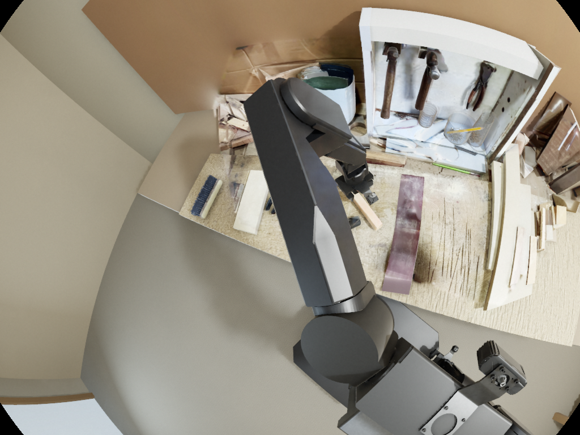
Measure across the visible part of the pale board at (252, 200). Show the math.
Physical size ≈ 9.5 cm
Edge pixels: (241, 198), (265, 204)
Size in pixels = sqrt((265 - 241)^2 + (204 - 198)^2) = 25 px
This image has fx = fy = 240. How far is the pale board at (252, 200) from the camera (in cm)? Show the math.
Depth = focal length * physical size / size in pixels = 240 * 9.5 / 25 = 91.2 cm
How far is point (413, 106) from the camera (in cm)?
78.5
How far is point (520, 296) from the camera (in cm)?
45.5
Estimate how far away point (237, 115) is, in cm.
98.8
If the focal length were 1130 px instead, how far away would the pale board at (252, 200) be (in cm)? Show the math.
Depth = focal length * physical size / size in pixels = 1130 * 9.5 / 25 = 429.4 cm
